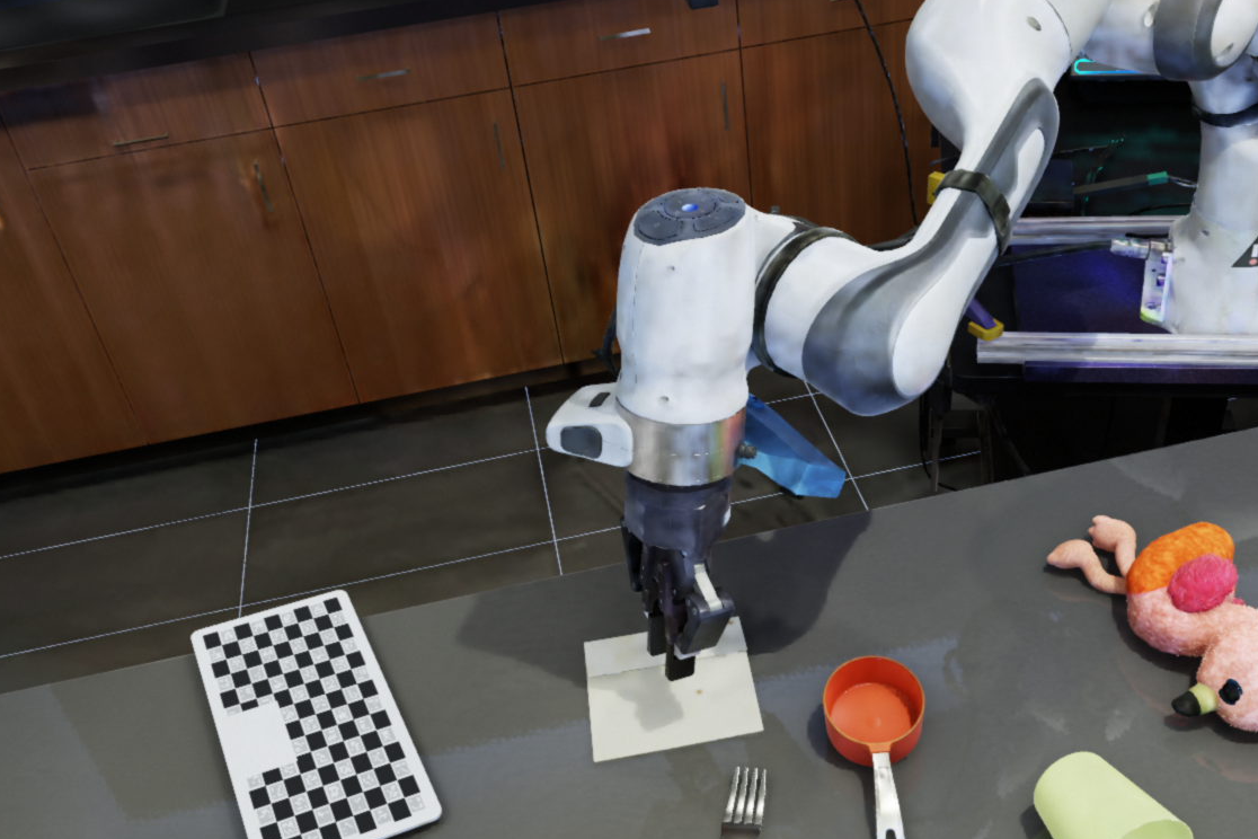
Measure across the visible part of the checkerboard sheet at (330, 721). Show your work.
Physical span ≈ 12.8 cm
Edges: (225, 757), (394, 701)
Apparent span = √((394 − 225)² + (757 − 701)²) = 178 px
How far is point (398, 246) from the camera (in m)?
2.64
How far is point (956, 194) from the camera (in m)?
0.84
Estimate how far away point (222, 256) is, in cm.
257.4
